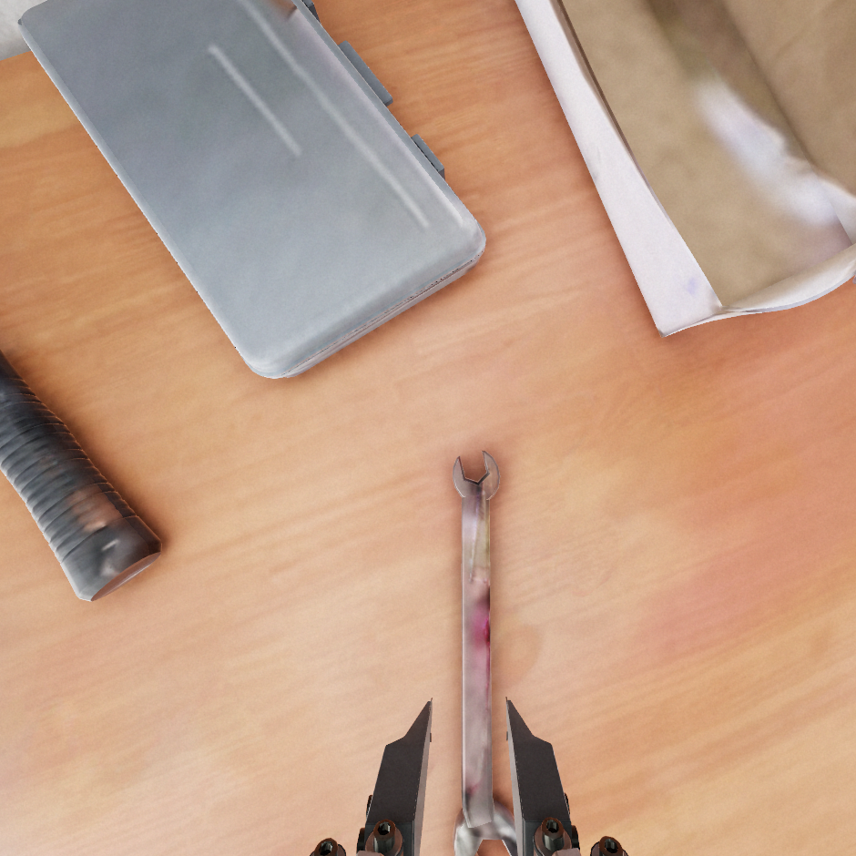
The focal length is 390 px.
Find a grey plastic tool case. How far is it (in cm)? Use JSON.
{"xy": [208, 136], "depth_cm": 18.7}
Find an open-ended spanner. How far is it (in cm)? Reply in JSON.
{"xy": [481, 812], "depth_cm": 17.0}
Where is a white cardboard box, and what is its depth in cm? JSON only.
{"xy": [732, 15], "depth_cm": 23.3}
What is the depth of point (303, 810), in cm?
17.9
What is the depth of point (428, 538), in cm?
19.5
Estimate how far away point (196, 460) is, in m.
0.201
